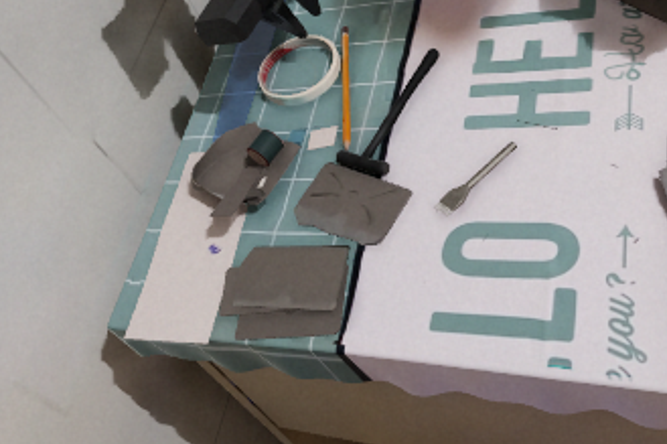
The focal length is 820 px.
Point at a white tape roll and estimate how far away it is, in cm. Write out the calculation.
Position in the image: (307, 41)
Endpoints: (262, 89), (336, 52)
Size in pixels = sqrt((336 - 262)^2 + (89 - 52)^2) = 83 px
True size ≈ 8.6 cm
Distance from the camera = focal length * true size / size in pixels = 820 * 8.6 / 83 = 85.0 cm
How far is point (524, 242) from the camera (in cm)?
63.6
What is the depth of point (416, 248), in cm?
67.1
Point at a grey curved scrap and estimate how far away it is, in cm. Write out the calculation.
Position in the image: (228, 155)
Endpoints: (200, 191), (255, 123)
Size in pixels = sqrt((255 - 200)^2 + (191 - 123)^2) = 87 px
True size ≈ 8.9 cm
Distance from the camera = focal length * true size / size in pixels = 820 * 8.9 / 87 = 83.9 cm
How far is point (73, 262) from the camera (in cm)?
78.9
